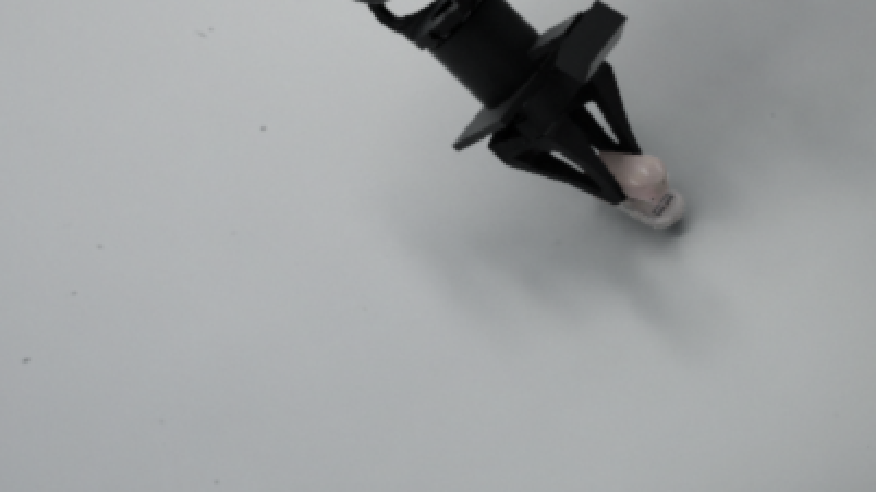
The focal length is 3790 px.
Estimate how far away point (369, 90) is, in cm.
254.1
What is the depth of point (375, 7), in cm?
238.8
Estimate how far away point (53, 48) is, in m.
2.62
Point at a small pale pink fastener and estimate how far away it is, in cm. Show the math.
Pixel: (654, 194)
Edge pixels: (635, 154), (655, 228)
Size in the image = sqrt((655 - 635)^2 + (228 - 154)^2) = 77 px
Real size: about 4.8 cm
Distance = focal length * real size / size in the image = 3790 * 4.8 / 77 = 236.3 cm
